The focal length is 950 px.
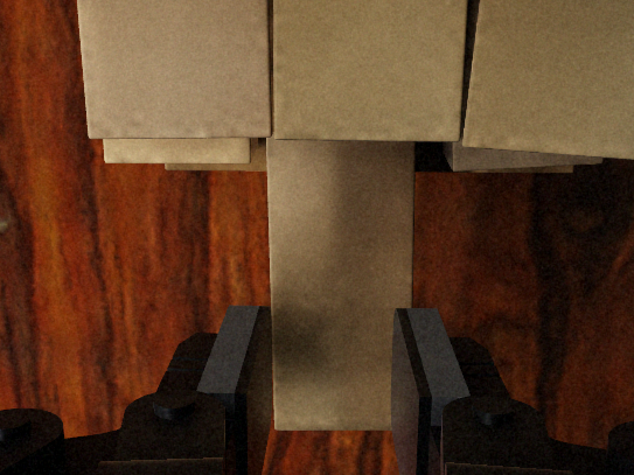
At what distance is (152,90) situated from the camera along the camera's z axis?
0.407ft

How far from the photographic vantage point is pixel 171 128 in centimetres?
12.5

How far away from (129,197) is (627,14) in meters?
0.15

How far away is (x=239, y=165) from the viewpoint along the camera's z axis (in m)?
0.17

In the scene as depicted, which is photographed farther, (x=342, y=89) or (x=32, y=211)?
(x=32, y=211)

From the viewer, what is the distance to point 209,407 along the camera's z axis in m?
0.11

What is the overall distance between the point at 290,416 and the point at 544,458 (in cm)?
7.4

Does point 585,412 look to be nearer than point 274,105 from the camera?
No

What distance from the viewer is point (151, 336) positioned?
0.811 ft

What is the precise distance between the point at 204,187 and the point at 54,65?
4.6cm

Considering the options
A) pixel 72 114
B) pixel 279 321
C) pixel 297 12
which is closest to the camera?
pixel 297 12

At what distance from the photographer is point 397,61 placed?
0.12 metres

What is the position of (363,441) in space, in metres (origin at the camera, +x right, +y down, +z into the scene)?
(0.013, 0.055, 0.254)

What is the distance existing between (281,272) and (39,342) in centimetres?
11.2

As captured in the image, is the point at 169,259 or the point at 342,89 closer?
the point at 342,89

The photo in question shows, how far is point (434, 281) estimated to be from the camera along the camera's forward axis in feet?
0.79

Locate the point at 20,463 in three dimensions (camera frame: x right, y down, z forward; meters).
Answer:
(-0.032, 0.025, 0.101)

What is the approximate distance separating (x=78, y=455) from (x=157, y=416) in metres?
0.01

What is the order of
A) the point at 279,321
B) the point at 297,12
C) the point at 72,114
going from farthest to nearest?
1. the point at 72,114
2. the point at 279,321
3. the point at 297,12

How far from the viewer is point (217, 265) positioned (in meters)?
0.24

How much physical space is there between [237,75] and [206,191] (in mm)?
114

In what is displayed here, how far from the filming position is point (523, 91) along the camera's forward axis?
0.404 feet

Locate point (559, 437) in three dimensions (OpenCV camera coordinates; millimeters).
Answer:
(65, 53, 252)
